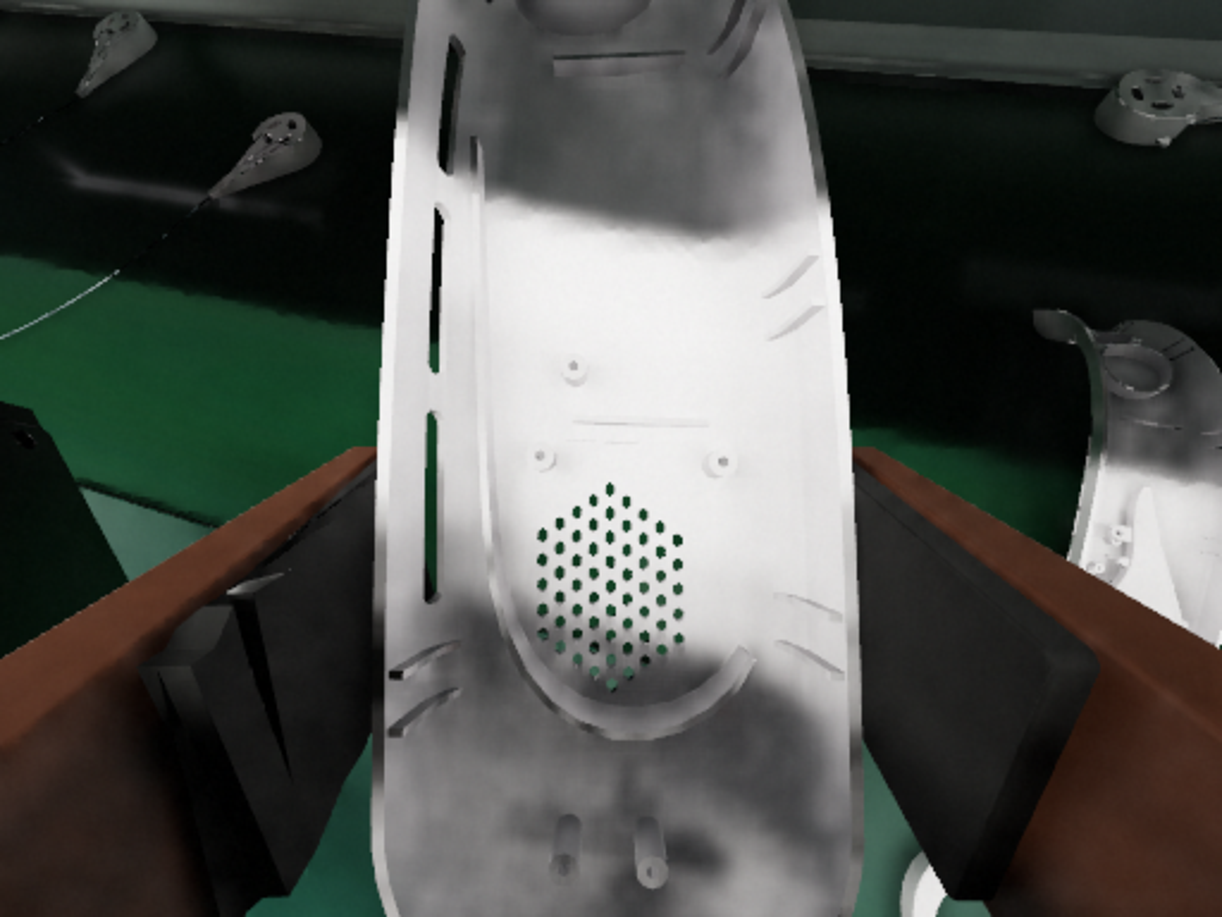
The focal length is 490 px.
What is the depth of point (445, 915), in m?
0.056
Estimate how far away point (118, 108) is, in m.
0.432
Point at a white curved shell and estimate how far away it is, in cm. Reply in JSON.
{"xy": [597, 292], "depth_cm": 7.6}
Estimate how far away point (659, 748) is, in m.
0.069
